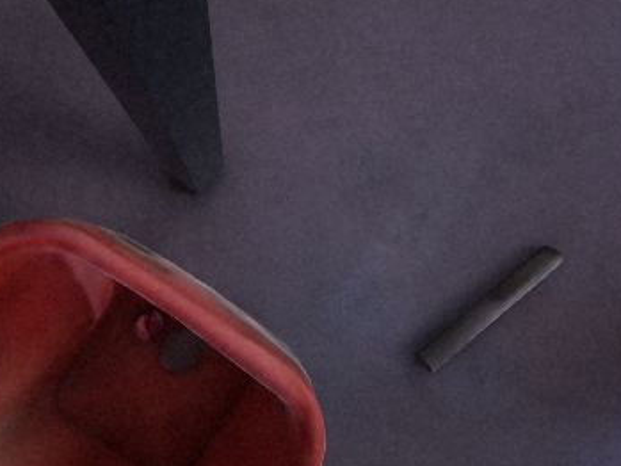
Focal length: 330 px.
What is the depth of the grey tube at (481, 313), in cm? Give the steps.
Real size ≈ 20.6 cm
Opposite edges: (420, 364), (557, 250)
Size in pixels = sqrt((557 - 420)^2 + (364 - 250)^2) = 178 px
Depth = focal length * real size / size in pixels = 330 * 20.6 / 178 = 38.2 cm
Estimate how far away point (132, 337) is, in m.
0.314
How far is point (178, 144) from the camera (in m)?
0.206
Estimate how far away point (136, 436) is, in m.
0.306
